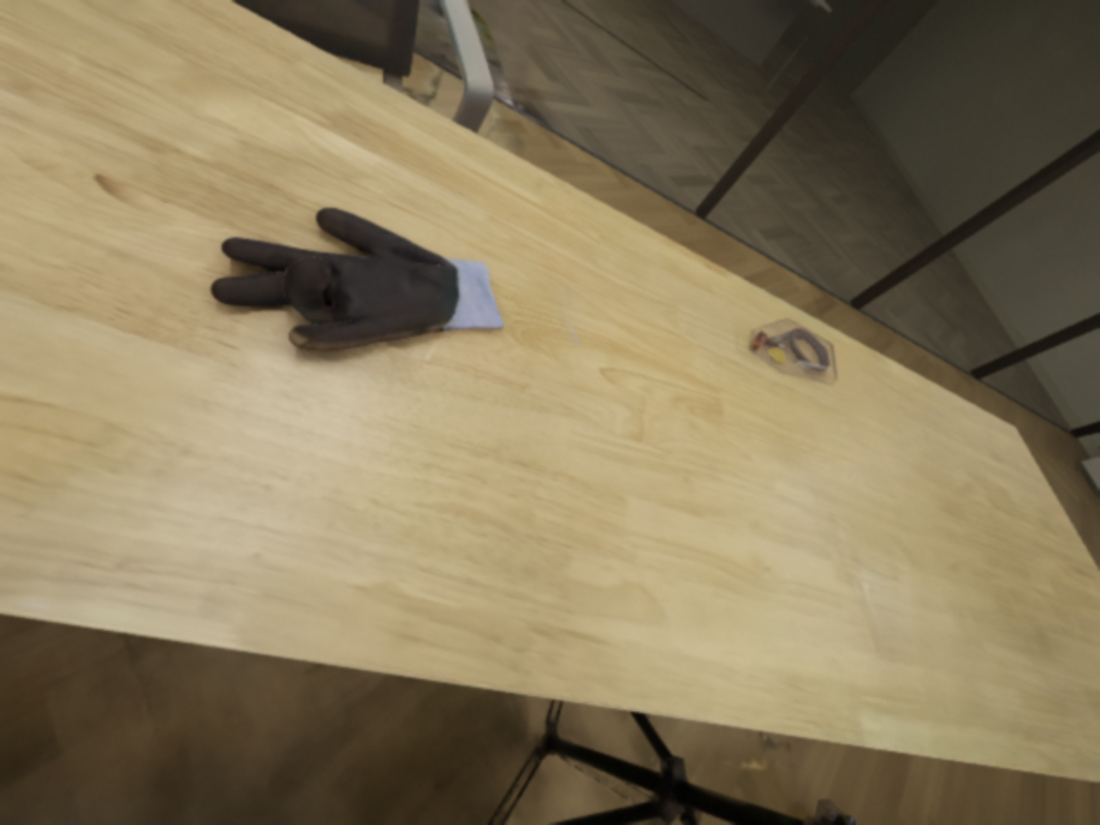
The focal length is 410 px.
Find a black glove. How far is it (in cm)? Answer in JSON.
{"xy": [365, 301], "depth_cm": 29.1}
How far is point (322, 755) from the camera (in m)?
0.673
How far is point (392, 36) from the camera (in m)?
0.781
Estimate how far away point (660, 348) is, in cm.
42.8
